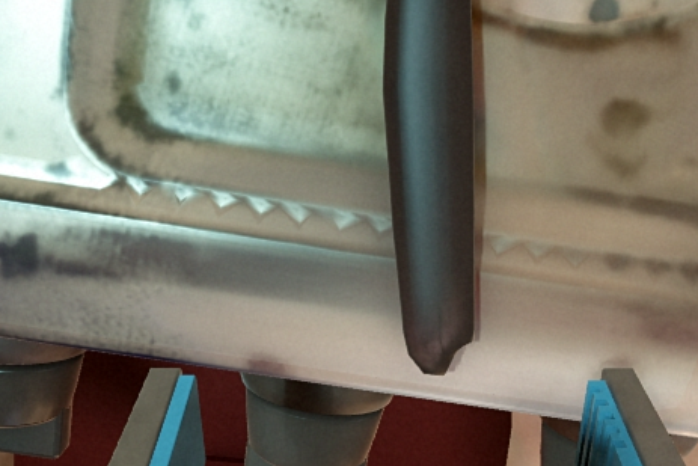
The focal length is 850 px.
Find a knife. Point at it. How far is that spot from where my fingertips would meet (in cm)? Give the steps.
Where the fingertips would meet: pixel (391, 418), depth ≈ 16.7 cm
Knife: pixel (413, 5), depth ≈ 17.9 cm
Forward = object depth - fingertip depth = 17.9 - 16.7 = 1.2 cm
Right of the fingertips ≈ 0.5 cm
Down from the fingertips ≈ -8.5 cm
Total distance = √(forward² + right² + down²) = √(1.2² + 0.5² + (-8.5)²) = 8.6 cm
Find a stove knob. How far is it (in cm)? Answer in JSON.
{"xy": [36, 410], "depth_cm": 25.4}
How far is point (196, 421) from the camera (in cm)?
16.3
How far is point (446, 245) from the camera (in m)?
0.187
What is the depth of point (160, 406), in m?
0.152
